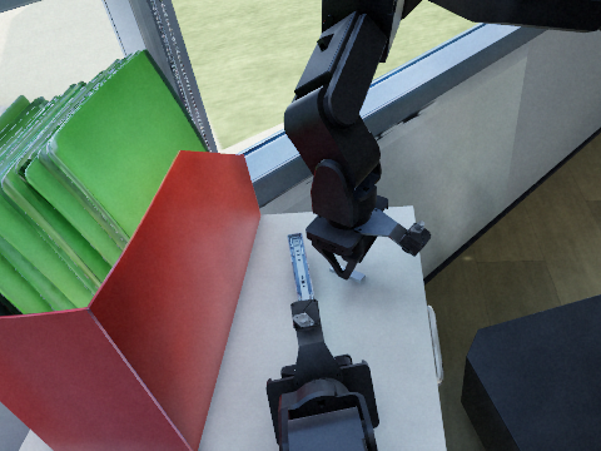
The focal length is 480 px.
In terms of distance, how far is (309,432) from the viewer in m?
0.369

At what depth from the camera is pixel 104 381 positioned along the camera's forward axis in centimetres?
42.4

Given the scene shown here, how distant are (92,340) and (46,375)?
7.9 centimetres

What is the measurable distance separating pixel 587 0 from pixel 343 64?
33.3 centimetres

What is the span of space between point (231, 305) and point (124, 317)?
24.8 cm

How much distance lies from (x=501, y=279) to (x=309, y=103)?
4.361 ft

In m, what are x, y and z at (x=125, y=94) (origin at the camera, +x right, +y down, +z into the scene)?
(-0.205, -0.154, 0.574)

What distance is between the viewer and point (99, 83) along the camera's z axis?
22.00 inches

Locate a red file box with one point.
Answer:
[59, 385]

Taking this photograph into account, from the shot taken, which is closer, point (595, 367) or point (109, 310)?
point (109, 310)

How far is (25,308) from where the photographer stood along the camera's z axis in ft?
1.364

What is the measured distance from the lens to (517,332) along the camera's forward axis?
1.150 meters

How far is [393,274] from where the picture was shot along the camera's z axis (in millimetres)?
663

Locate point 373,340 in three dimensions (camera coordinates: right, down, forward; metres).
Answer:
(0.090, 0.141, 0.588)

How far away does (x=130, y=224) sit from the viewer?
52.1 centimetres

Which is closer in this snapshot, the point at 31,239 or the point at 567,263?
the point at 31,239

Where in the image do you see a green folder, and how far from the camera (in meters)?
[11,113], 0.512 meters

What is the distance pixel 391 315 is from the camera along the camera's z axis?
2.008 feet

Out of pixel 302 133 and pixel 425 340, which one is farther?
pixel 425 340
